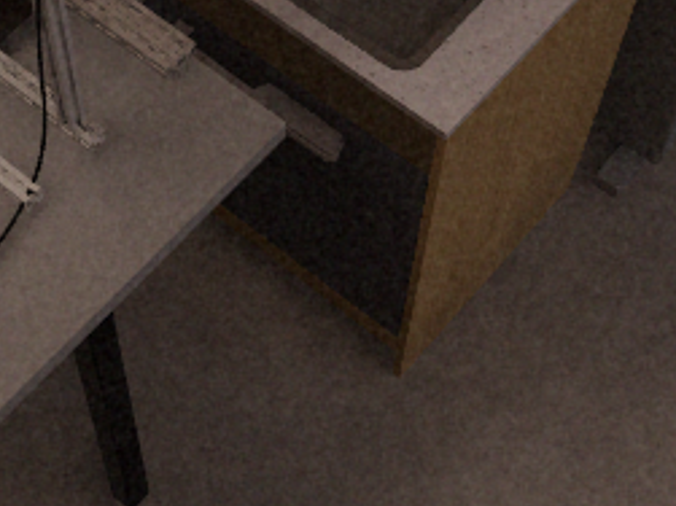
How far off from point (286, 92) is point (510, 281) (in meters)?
0.568

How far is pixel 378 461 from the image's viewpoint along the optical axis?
6.390 ft

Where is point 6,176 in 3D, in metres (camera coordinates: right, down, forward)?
(-0.309, -0.072, 1.399)

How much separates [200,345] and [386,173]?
50.6cm

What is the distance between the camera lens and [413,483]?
1.937 meters

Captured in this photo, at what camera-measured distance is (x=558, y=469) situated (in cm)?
195.4

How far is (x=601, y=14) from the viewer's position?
1681 millimetres

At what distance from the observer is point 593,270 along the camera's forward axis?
208.9 centimetres

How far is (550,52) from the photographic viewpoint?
5.247 feet

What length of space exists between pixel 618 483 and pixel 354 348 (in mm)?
375

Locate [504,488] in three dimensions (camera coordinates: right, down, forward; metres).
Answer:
(0.209, 0.297, 1.939)

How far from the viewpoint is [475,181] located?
1.677 metres

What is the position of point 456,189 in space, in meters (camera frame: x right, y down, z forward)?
(0.125, -0.067, 1.630)

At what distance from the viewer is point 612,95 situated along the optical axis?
2078 millimetres

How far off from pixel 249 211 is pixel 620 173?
53.9 cm

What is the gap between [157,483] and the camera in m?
1.920
